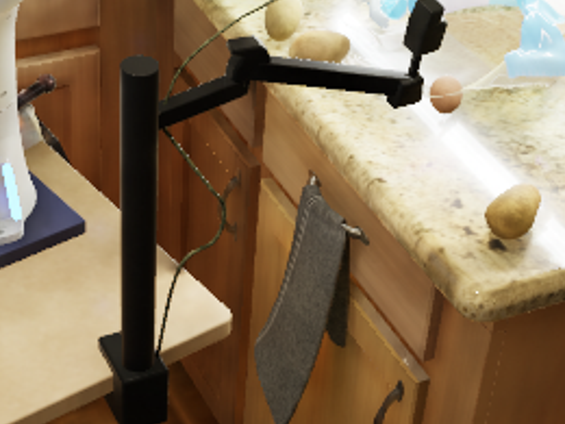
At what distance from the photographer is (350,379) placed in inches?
76.21

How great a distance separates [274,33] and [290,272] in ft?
1.000

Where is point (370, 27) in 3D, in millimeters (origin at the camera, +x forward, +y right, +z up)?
(1958, 116, 243)

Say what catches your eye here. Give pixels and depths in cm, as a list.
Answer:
- hanging grey towel (283, 377): 192.7 cm

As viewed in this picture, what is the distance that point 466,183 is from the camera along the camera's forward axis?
5.552 ft

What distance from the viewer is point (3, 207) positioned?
5.274 feet

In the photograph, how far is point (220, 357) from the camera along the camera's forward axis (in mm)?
2383

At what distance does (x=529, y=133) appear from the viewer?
178.2 cm

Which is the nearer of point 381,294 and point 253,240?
point 381,294

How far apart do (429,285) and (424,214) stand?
0.084m

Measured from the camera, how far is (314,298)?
6.039ft

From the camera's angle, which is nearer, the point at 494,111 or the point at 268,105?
the point at 494,111

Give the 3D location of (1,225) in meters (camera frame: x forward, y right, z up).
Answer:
(1.613, -0.309, -0.014)

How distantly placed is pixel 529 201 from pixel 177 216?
903 millimetres

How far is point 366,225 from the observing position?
1.774 metres

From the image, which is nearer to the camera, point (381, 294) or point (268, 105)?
point (381, 294)

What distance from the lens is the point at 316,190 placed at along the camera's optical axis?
1.837 meters

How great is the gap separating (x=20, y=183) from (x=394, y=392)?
0.520 m
